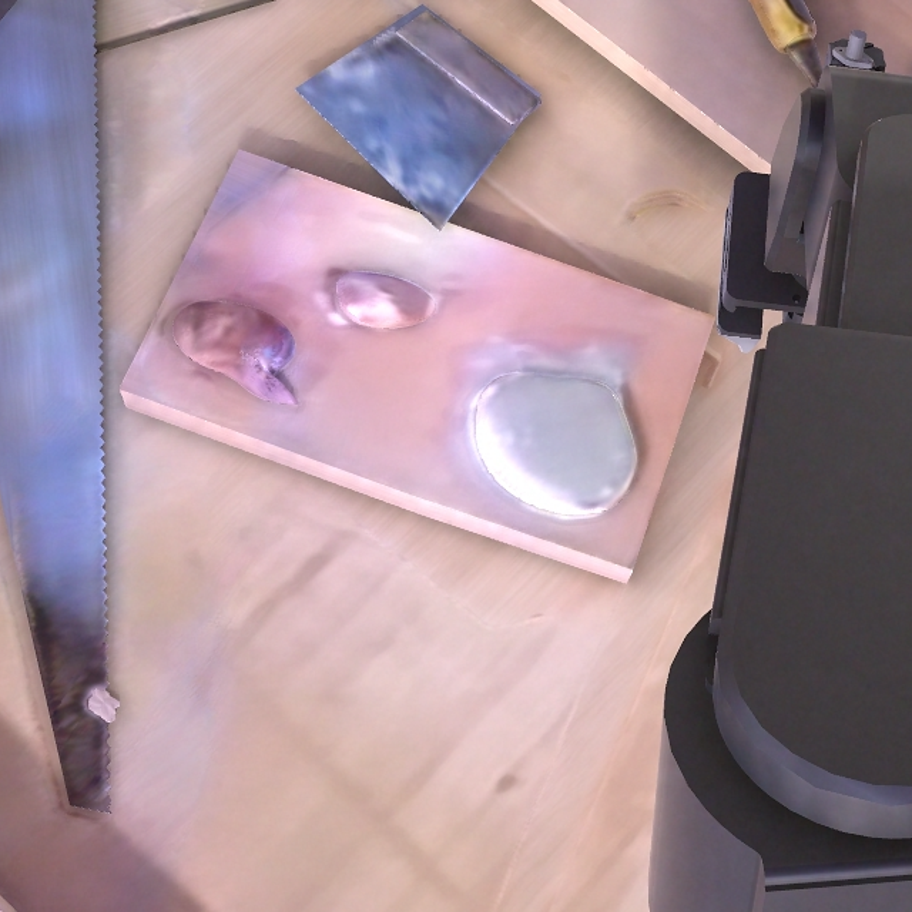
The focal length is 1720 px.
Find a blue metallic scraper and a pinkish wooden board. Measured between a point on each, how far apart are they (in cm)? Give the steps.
Blue metallic scraper: at (409, 77), depth: about 95.4 cm
Pinkish wooden board: at (295, 308), depth: about 88.5 cm
Gap across the image: about 14.4 cm
Depth gap = 95.4 - 88.5 = 6.9 cm
Straight-line distance = sqrt(gap across the image^2 + depth gap^2) = sqrt(14.4^2 + 6.9^2) = 16.0 cm
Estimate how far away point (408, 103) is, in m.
0.94
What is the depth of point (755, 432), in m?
0.48
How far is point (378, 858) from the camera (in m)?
0.81
